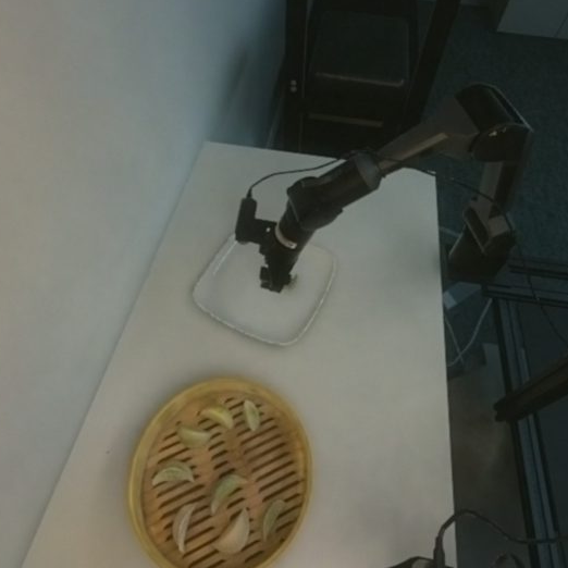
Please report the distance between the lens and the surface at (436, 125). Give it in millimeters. About 514 millimeters
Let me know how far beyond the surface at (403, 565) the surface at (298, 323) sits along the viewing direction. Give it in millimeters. About 357 millimeters
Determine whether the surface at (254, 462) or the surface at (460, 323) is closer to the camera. The surface at (254, 462)
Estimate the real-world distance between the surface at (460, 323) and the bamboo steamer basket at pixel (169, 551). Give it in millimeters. About 1347 millimeters
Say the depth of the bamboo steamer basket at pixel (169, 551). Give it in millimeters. About 629 millimeters
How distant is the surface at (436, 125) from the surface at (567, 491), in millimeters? About 620 millimeters
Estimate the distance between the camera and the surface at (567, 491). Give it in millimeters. About 702 millimeters
